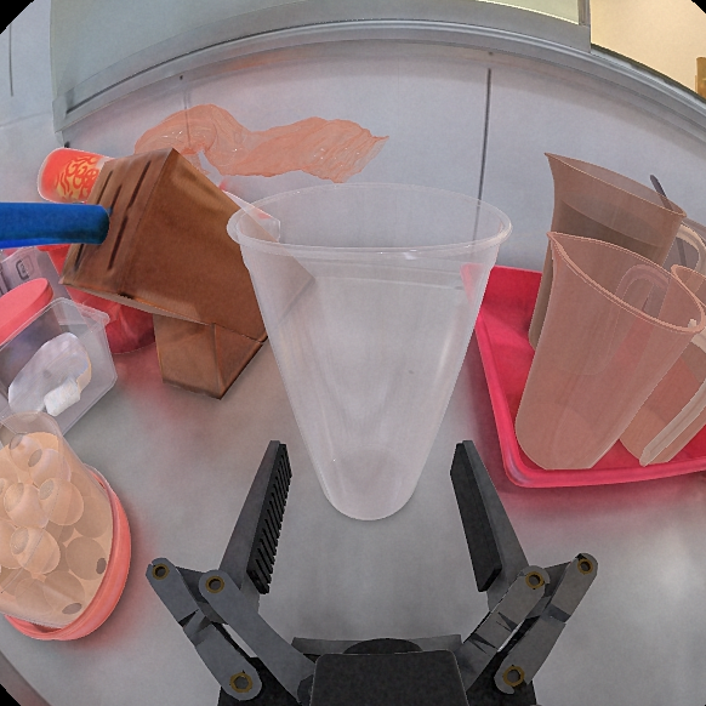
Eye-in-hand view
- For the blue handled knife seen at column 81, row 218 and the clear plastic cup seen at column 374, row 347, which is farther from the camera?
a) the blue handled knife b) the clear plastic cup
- a
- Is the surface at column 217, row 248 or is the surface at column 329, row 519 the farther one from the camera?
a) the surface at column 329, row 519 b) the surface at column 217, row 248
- b
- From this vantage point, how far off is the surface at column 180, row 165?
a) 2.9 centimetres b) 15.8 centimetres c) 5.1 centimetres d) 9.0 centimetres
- b
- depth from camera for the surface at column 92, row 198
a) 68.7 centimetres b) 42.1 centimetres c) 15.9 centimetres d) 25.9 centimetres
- c
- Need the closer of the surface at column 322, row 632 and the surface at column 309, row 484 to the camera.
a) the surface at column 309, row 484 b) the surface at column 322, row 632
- b
